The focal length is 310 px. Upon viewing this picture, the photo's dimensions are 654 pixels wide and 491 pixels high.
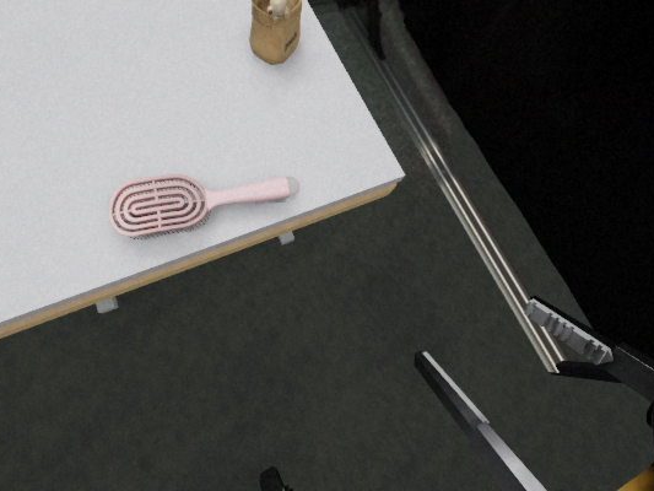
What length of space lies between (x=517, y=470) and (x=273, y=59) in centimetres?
54.3

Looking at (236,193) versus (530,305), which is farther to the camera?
(236,193)

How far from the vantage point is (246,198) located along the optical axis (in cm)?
38.7

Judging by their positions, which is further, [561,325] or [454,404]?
[561,325]

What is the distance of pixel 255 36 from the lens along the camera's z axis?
1.508 feet

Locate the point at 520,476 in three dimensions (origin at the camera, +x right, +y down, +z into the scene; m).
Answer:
(0.074, 0.091, 0.128)

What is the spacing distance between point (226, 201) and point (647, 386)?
38.2cm

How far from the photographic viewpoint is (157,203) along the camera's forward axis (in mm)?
358

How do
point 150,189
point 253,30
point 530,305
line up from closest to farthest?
point 530,305
point 150,189
point 253,30

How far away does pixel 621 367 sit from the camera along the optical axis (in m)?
0.172

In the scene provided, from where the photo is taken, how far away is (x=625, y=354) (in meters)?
0.168

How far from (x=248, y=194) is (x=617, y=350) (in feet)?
1.159

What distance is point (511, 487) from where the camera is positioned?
0.438ft

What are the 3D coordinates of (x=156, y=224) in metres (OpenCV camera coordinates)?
(-0.207, -0.027, 0.349)

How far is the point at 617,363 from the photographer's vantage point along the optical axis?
0.566 feet

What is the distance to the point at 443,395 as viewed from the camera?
16.4 centimetres
